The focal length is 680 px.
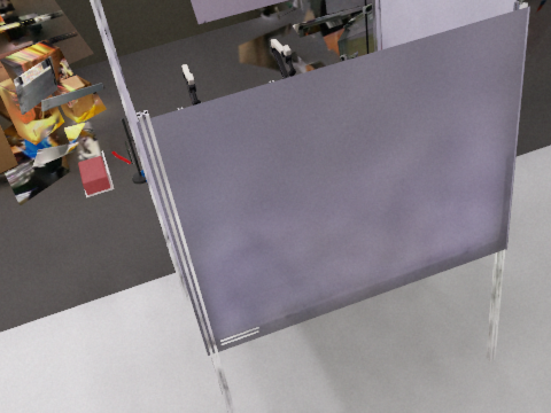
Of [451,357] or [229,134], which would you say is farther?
[451,357]

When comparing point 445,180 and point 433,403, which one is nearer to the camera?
point 445,180

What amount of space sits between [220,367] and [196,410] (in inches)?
27.65

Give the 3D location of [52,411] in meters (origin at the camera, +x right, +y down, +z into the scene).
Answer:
(-1.078, 0.989, 3.268)

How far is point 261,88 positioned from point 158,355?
193.1 cm

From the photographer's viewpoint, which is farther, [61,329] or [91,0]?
[61,329]

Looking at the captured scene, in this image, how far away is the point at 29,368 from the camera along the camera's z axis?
3501mm

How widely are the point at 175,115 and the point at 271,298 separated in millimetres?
840

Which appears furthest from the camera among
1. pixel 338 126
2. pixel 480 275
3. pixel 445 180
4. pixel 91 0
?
pixel 480 275

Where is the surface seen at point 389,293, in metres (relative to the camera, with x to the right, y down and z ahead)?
(0.597, 0.453, 3.570)

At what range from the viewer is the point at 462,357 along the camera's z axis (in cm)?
319.0

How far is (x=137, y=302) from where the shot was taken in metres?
3.777

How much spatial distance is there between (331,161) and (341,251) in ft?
1.299

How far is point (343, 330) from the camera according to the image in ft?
11.195

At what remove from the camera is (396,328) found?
3.378m

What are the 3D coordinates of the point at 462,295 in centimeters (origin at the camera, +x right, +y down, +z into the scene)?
(95.2, 45.4, 348.9)

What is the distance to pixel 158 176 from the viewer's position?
79.16 inches

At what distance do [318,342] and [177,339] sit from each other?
73.7 centimetres

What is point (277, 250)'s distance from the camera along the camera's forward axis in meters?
2.332

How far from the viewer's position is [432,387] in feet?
10.122

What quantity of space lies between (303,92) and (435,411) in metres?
1.686

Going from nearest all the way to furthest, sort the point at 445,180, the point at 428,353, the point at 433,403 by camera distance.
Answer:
1. the point at 445,180
2. the point at 433,403
3. the point at 428,353

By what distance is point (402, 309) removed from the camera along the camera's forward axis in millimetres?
3472
